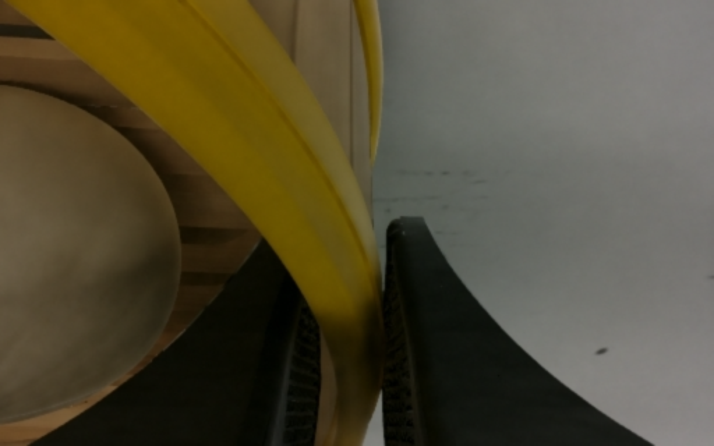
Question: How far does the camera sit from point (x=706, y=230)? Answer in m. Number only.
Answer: 0.204

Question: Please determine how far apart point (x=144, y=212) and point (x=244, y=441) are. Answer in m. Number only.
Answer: 0.053

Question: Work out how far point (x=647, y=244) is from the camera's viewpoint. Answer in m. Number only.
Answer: 0.209

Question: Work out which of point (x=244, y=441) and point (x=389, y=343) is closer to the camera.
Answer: point (x=244, y=441)

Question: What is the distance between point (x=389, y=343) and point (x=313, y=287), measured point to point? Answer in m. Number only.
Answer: 0.030

